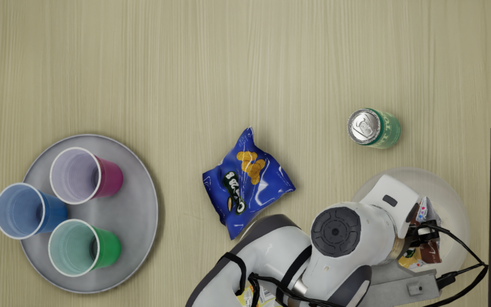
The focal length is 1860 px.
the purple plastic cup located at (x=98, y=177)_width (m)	0.09
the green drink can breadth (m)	0.06
